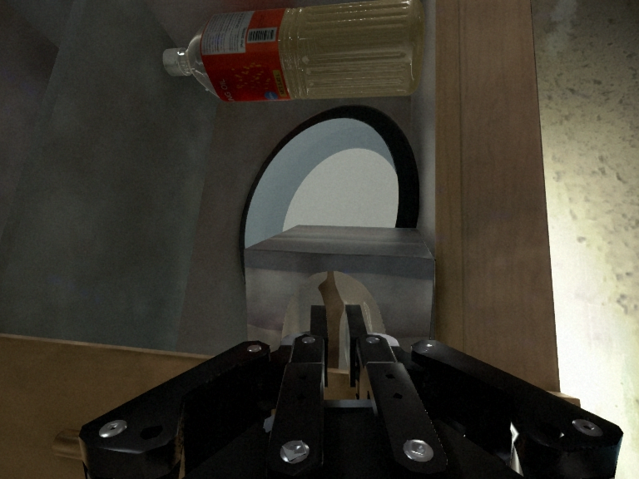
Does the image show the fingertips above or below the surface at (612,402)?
above
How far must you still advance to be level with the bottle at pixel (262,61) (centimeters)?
23.4 cm
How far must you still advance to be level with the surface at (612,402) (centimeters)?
21.1 cm
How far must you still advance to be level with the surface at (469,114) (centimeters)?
8.4 cm
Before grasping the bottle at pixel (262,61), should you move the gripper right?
no
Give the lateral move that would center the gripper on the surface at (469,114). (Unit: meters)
right by 0.094 m
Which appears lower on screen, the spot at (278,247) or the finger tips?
the finger tips
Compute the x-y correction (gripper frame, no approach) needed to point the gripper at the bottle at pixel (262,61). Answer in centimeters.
left by 7.0 cm; up by 19.6 cm
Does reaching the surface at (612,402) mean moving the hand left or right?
right
